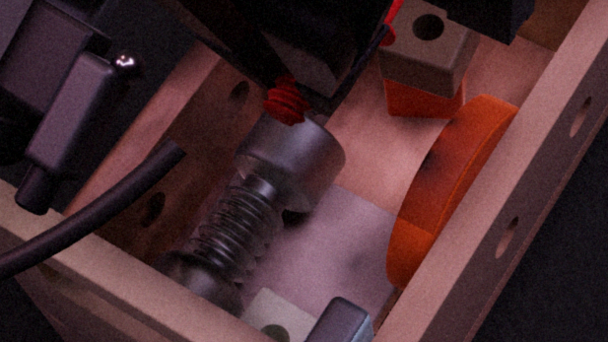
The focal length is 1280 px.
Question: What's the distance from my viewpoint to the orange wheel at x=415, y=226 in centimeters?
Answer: 39.9

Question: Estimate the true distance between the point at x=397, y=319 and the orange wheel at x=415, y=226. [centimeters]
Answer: 3.1

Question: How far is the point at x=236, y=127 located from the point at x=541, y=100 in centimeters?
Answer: 12.0

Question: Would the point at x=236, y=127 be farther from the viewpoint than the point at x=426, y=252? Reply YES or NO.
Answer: YES.

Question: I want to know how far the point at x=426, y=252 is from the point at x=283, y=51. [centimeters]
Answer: 11.5

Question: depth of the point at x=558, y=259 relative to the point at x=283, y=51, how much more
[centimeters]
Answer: 15.9

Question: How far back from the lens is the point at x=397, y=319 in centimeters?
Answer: 38.9

